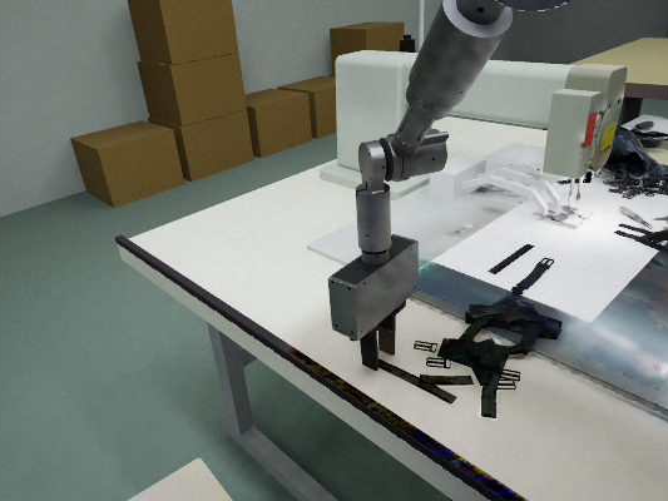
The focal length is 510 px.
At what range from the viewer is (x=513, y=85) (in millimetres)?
1066

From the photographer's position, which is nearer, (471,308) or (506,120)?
(471,308)

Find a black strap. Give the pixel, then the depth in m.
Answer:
(446, 396), 0.711 m

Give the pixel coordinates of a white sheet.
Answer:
[590,266]

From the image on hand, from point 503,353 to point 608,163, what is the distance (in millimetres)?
864

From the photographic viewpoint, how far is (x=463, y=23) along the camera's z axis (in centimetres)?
41.7

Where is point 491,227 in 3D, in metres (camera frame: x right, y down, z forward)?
(0.343, -0.050, 1.136)

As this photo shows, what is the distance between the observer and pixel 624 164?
136.5 cm

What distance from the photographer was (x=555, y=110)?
976mm

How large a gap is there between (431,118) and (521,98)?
2.086ft

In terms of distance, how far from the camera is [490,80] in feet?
3.595

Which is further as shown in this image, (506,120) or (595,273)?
(506,120)

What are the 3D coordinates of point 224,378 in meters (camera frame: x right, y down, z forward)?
(-0.307, 0.361, 1.434)

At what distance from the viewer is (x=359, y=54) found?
1.362 meters

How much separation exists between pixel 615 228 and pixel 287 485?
103.0 cm

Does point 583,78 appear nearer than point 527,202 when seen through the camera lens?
Yes

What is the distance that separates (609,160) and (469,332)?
2.756 ft

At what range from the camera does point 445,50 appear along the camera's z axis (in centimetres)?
43.8

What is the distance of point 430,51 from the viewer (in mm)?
453

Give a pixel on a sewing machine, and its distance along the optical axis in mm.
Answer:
(553, 107), 977 mm
